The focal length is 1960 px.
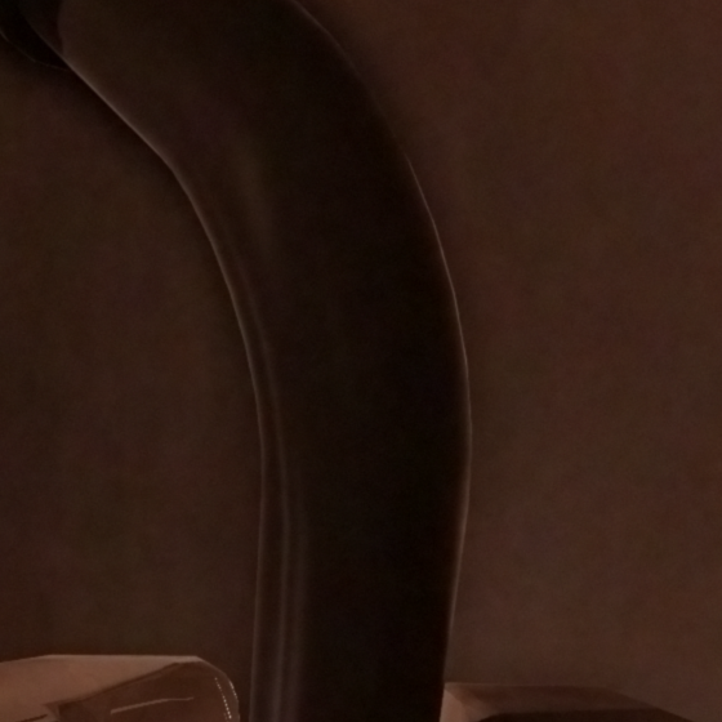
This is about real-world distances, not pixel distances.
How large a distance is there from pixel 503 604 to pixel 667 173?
32 mm

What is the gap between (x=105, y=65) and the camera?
78 millimetres

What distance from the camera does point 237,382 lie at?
0.107 m

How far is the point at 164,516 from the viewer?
0.109 metres

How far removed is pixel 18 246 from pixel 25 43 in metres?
0.012

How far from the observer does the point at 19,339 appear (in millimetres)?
97

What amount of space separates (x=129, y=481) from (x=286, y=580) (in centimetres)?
3.2

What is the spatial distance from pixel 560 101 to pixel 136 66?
3.8 cm

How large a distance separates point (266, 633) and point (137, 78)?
0.89 inches

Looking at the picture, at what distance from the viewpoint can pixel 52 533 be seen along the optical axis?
105mm

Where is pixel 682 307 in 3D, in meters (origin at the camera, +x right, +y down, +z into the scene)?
(0.020, -0.003, 0.124)

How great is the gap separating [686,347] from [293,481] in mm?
59

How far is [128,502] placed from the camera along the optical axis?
10.7cm

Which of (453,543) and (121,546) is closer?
(453,543)

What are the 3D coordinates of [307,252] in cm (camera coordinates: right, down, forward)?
(-0.2, -0.4, 7.0)

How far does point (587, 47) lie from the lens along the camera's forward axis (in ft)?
0.352

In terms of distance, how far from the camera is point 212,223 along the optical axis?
73mm

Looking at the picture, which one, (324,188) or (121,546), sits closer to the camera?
(324,188)

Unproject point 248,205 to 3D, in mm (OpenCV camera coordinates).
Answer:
(-4, -6, 71)

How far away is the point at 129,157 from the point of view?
0.095 meters
